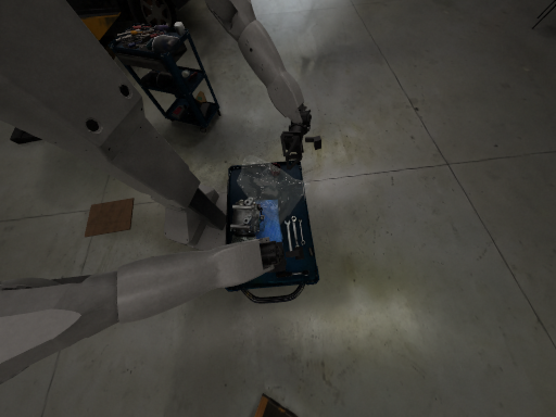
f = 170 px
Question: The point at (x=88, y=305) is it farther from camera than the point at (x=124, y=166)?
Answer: no

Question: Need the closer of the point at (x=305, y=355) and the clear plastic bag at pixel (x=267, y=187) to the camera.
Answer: clear plastic bag at pixel (x=267, y=187)

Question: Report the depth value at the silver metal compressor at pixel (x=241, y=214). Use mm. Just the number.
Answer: 682

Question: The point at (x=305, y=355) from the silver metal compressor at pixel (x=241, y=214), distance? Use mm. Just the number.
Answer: 1256

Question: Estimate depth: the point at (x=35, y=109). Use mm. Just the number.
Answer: 309

